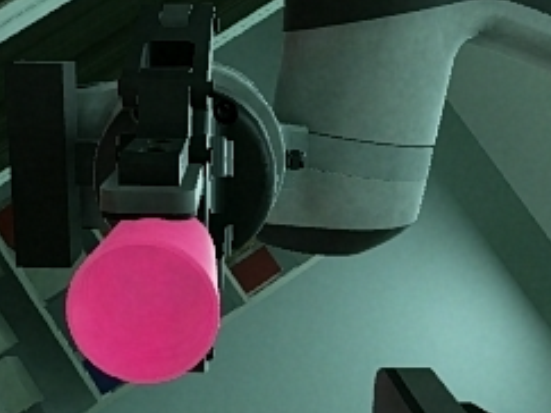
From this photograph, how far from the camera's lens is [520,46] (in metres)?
0.418

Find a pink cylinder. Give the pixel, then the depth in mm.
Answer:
(134, 296), 180 mm

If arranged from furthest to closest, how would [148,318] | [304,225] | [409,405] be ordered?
[304,225]
[148,318]
[409,405]

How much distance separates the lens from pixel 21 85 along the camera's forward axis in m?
0.295

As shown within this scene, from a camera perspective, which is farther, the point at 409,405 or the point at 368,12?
the point at 368,12

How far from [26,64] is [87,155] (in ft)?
0.159

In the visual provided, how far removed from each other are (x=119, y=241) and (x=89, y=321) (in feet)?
0.078

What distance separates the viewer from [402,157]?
39.5cm

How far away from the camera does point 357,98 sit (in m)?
0.381

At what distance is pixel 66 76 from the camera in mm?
302

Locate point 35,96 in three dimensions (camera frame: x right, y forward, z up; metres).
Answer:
(-0.102, 0.296, 0.047)

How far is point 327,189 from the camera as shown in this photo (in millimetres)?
392

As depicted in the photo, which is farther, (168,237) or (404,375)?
(168,237)

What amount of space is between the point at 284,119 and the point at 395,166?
6.6 cm

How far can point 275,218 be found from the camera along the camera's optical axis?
0.403m

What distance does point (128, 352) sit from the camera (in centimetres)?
15.3

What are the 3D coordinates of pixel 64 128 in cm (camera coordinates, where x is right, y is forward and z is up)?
(-9.1, 30.0, 3.4)

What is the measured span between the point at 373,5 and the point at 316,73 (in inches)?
1.73
